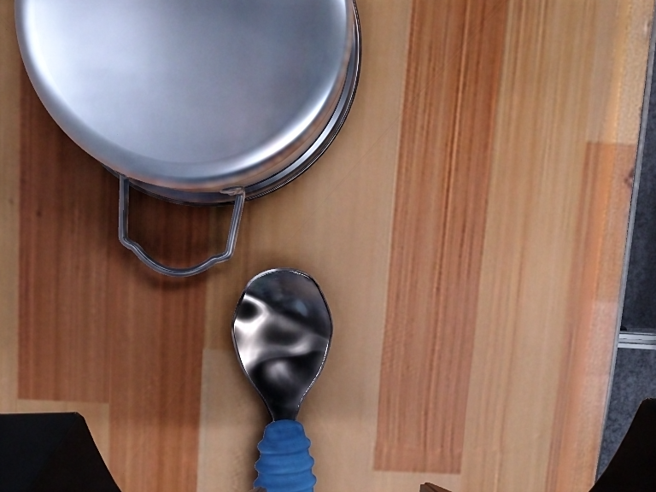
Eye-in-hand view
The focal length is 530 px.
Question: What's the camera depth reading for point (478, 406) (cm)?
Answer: 18.4

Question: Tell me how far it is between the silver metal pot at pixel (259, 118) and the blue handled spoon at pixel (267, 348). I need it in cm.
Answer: 7.7

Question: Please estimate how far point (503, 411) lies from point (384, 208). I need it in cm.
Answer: 8.2

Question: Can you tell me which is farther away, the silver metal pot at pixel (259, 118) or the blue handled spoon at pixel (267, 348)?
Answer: blue handled spoon

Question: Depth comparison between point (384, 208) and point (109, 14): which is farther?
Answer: point (384, 208)

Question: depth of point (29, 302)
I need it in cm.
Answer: 17.4

